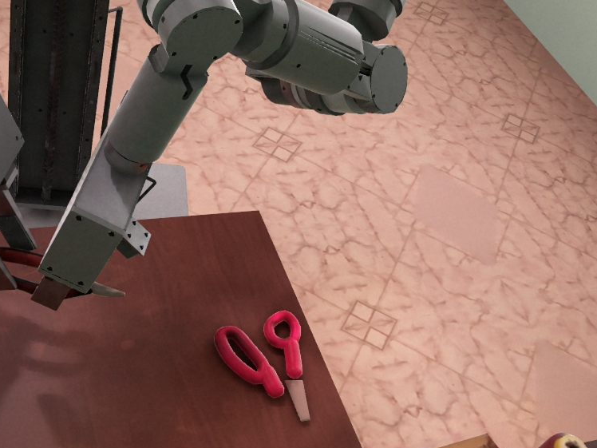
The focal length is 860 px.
Prompt: Is the separation between the point at <335, 17> and the camera under 0.3 metres? Answer yes or no.
Response: no

Prompt: From this vantage point, how far off is the point at <92, 29> in metres?
Response: 1.269 metres

Prompt: distance from camera to the point at <385, 94> in metres?
Response: 0.811 metres

Prompt: Report the point-to-point distance between the point at <273, 44> and the point at <371, 33>. Give it in metres.
Response: 0.245 metres

